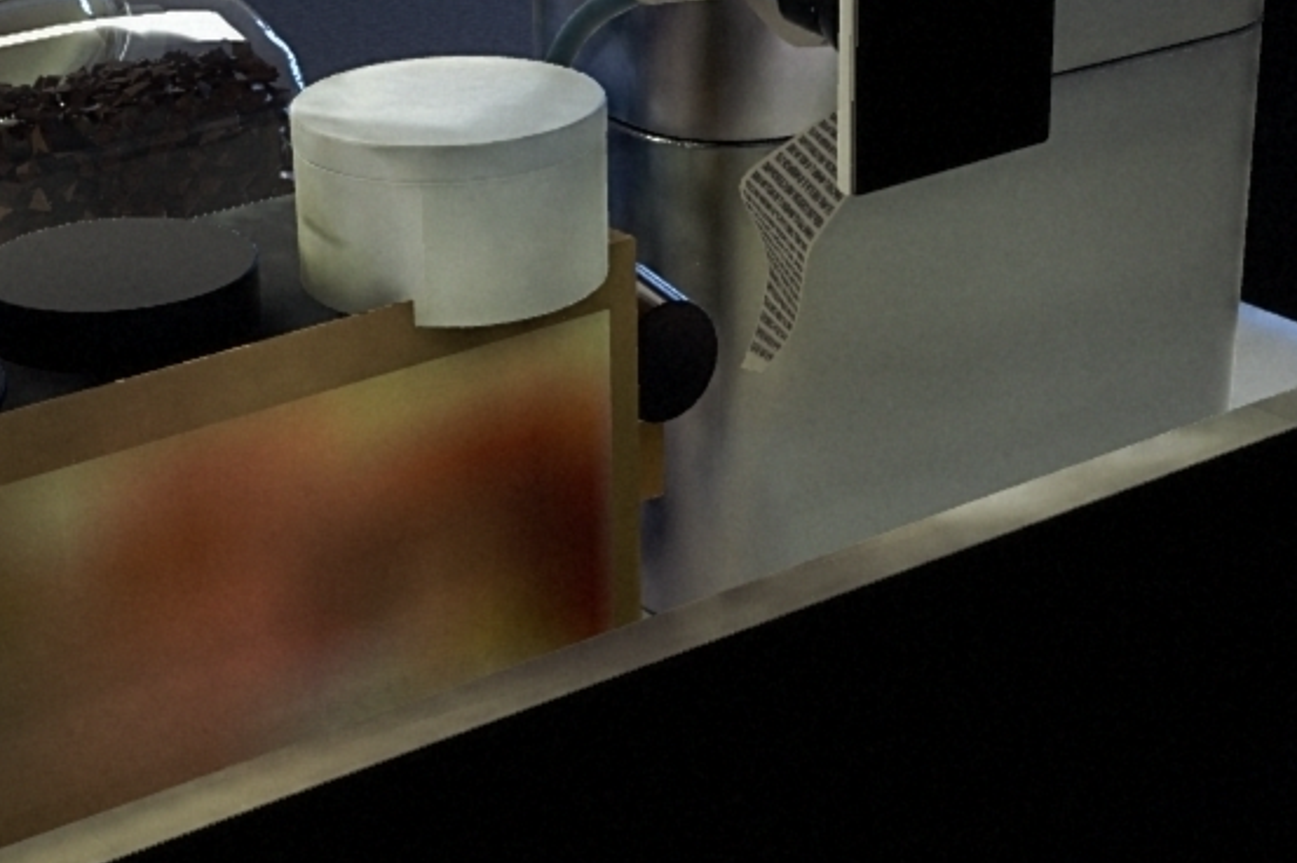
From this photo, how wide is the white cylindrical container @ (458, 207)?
75 mm
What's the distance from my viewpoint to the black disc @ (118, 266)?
758 mm
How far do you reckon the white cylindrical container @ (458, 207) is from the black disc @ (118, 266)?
83 mm
